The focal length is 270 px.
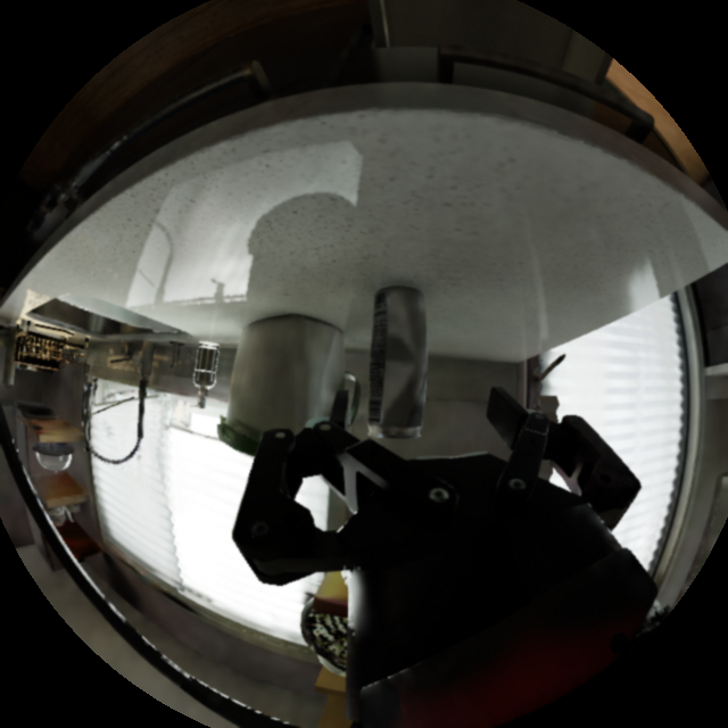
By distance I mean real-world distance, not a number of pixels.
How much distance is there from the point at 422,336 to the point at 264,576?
0.785 feet

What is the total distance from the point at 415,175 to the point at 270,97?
0.427ft

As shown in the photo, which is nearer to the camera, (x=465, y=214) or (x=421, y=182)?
(x=421, y=182)

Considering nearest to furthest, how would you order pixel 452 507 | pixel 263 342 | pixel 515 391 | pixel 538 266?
1. pixel 452 507
2. pixel 538 266
3. pixel 263 342
4. pixel 515 391

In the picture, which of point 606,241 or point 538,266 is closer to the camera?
point 606,241

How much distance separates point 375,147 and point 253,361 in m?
0.368

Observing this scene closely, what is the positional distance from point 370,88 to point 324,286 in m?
0.218

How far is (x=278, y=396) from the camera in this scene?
37.3cm

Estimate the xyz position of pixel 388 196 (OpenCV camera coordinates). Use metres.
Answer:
(0.015, -0.103, 0.145)

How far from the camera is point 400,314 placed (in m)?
0.265

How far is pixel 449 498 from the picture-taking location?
66 millimetres

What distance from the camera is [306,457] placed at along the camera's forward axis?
4.15 inches

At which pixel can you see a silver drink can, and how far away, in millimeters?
(387,357), 267 millimeters

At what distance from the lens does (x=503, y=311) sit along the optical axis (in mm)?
312

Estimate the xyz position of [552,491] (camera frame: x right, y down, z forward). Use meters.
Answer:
(0.064, 0.043, 0.070)

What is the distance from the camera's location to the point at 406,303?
0.869ft

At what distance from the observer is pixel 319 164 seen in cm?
12.0

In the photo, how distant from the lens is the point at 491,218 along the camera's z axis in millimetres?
150
